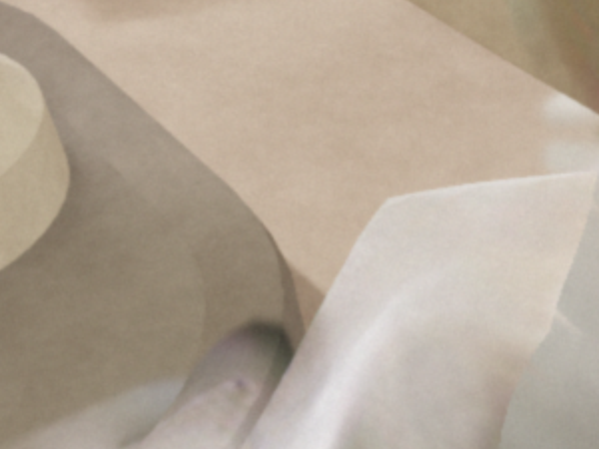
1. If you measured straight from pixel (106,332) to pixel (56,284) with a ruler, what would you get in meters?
0.025
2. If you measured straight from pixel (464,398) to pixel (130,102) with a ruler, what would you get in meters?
0.186
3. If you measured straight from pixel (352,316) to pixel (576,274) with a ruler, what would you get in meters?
0.049
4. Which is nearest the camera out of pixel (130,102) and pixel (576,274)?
pixel (576,274)
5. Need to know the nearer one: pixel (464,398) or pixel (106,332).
pixel (464,398)
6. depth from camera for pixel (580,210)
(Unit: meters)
0.327
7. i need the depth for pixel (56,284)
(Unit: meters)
0.376
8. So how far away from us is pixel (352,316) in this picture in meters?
0.313
